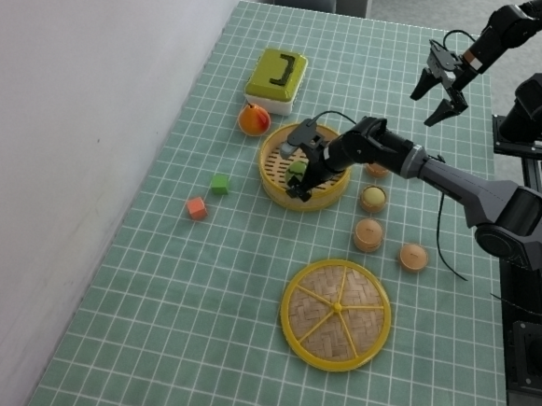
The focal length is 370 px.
What's the minimum gripper opening that fits around the orange red pear @ [249, 121]? In millimetres, please.
Answer:
about 78 mm
Find the distance between the green lidded storage box @ [278, 83] and the orange red pear @ [249, 121]. In millimetres, please.
Answer:
about 135 mm
Compute the depth of the orange red pear @ [249, 121] in camera coordinates. In millimetres, please.
Answer:
about 915 mm
